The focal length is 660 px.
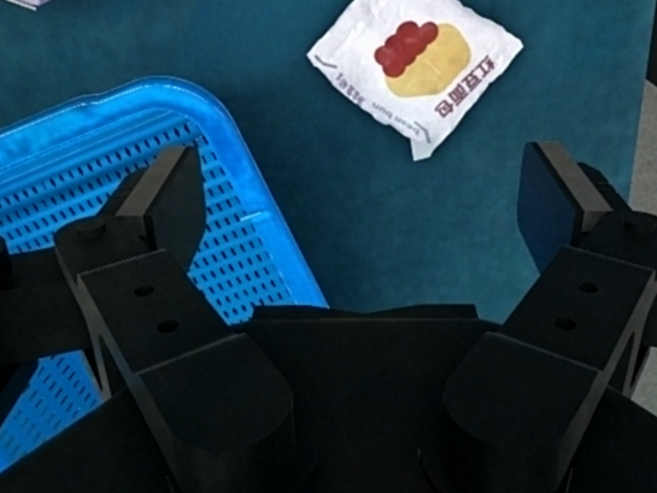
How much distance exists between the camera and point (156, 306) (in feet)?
0.27

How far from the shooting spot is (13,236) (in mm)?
484

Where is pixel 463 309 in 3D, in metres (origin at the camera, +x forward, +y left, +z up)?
(0.092, -0.019, -0.009)

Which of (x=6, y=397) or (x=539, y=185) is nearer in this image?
(x=6, y=397)

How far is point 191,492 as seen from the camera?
0.209ft

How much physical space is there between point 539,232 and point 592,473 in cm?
7.7

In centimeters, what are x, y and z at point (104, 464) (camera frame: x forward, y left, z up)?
(7.0, 2.3, -2.2)

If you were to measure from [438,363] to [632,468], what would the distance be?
24mm

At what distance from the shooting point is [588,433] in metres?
0.07

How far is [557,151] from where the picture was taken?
5.43 inches

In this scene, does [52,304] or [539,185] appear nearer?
[52,304]

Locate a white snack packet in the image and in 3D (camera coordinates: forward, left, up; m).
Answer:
(386,51), at (0.384, -0.034, 0.116)

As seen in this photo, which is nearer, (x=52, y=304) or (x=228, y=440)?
(x=228, y=440)

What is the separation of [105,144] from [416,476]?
42.0cm

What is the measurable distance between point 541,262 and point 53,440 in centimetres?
9.8

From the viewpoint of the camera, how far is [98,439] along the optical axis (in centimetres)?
7.3

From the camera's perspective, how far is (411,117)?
1.330 ft

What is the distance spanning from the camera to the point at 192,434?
0.201 feet
